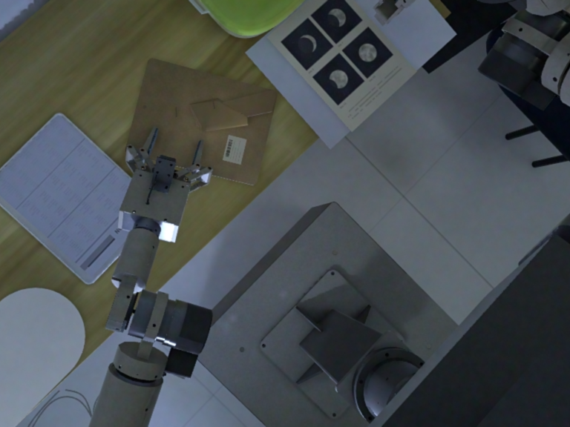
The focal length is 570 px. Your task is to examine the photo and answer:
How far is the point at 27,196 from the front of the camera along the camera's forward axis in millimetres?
852

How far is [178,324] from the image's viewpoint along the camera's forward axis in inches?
26.22

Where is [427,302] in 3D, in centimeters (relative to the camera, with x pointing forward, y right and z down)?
(140.1, 34.5, 21.8)

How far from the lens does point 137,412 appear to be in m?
0.664

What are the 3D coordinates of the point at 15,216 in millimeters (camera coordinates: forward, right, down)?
(850, -410, 5)

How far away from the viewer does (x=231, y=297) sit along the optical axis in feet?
4.665

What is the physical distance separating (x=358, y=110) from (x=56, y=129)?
18.97 inches

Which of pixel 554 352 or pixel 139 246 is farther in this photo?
pixel 139 246

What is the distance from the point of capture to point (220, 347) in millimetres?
1318

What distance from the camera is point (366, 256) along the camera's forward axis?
138.2cm

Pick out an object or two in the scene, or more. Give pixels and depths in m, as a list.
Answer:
- picture sheet (354, 50): 0.947 m
- white arched board (47, 345): 0.854 m

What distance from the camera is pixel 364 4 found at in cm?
95.6

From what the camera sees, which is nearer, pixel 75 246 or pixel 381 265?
pixel 75 246

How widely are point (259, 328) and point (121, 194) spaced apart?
0.582 metres

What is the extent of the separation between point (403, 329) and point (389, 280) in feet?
0.404

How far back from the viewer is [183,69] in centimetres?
90.3

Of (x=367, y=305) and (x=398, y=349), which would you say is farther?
(x=367, y=305)

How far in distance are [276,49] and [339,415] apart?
2.834 feet
